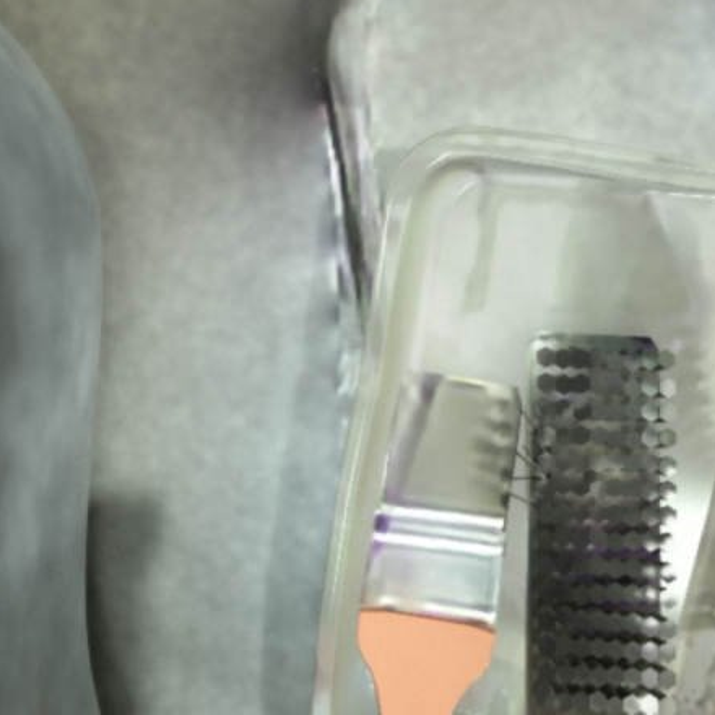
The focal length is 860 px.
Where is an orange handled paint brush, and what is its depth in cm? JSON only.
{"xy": [444, 512], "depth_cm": 23.4}
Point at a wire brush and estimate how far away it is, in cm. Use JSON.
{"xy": [567, 645], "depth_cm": 21.5}
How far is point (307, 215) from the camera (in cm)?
24.5
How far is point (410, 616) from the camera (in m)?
0.229
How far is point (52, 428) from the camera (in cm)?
19.4
